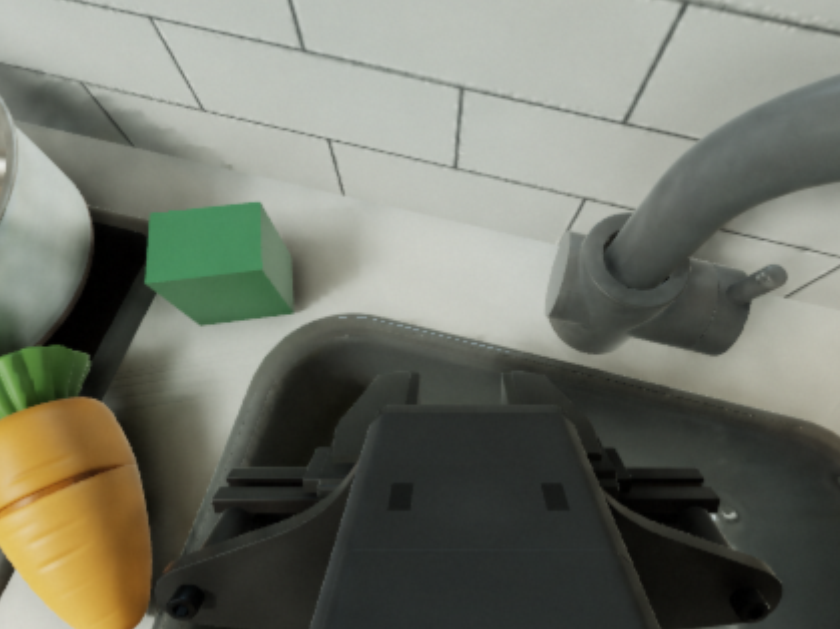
What does the green block measure across (millimeters)?
Answer: 51 mm.
distance from camera to the green block (millimeters)?
Answer: 159 mm.
